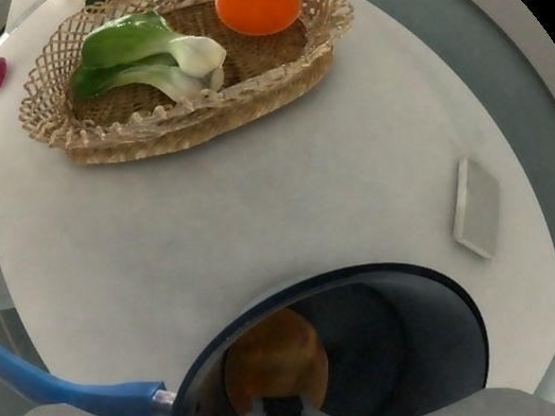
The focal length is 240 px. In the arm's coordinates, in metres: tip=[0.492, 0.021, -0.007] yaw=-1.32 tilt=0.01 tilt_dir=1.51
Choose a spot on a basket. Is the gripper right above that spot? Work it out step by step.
Basket: pixel (104, 122)
Where the gripper would land: (278, 393)
Offset right in the image ≈ -0.154 m
Offset up in the image ≈ 0.197 m
Image right, in the arm's axes = (cos(yaw), sin(yaw)) = (cos(-1.32), sin(-1.32)) = (0.248, -0.969)
Image up, in the arm's axes = (-sin(yaw), cos(yaw)) = (0.969, 0.248)
Move = offset right × image right + offset up × image up = -0.154 × (0.248, -0.969) + 0.197 × (0.969, 0.248) = (0.153, 0.198) m
Target = tip + move = (0.492, 0.021) + (0.153, 0.198) = (0.645, 0.219) m
Distance to move = √(0.153² + 0.198²) = 0.250 m
Lined up (within 0.02 m)? 0.250 ≥ 0.02, so no
